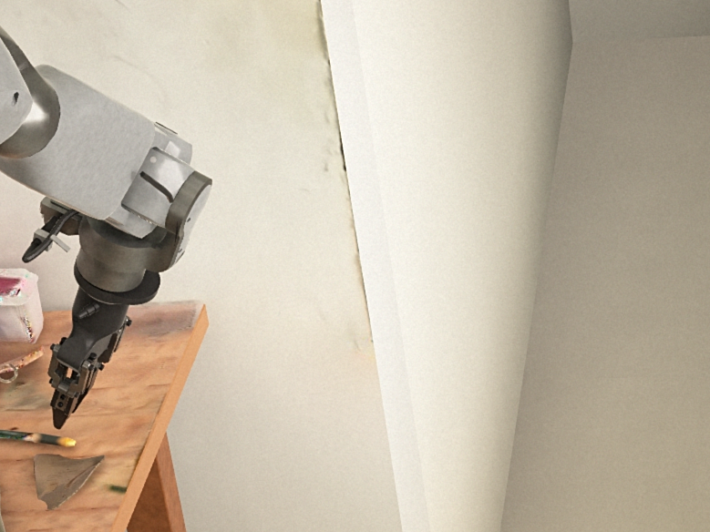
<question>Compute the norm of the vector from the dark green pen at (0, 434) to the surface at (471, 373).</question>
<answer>The direct distance between the dark green pen at (0, 434) and the surface at (471, 373) works out to 1.03 m.</answer>
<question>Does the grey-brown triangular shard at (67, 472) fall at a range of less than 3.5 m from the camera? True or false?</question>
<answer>true</answer>
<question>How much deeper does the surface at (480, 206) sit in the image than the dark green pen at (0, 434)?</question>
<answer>Seen from the camera, the surface at (480, 206) lies further off than the dark green pen at (0, 434) by about 1.05 m.</answer>
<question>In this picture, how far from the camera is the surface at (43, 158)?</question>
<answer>Measured from the camera, the surface at (43, 158) is 2.39 m away.</answer>
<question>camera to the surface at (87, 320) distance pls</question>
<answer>The photo places the surface at (87, 320) at a depth of 2.71 m.</answer>
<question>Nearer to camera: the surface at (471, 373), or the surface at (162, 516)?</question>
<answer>The nearer to the camera, of the surface at (471, 373) and the surface at (162, 516), is the surface at (162, 516).</answer>
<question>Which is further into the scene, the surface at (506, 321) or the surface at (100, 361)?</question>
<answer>Between the surface at (506, 321) and the surface at (100, 361), the more distant from the lens is the surface at (506, 321).</answer>
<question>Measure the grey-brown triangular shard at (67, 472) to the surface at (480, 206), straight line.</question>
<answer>The estimated distance from the surface at (480, 206) to the grey-brown triangular shard at (67, 472) is 1.23 m.</answer>
